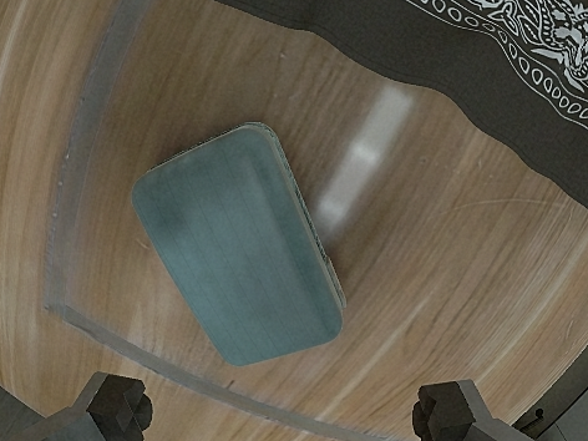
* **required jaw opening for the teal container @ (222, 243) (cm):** 7
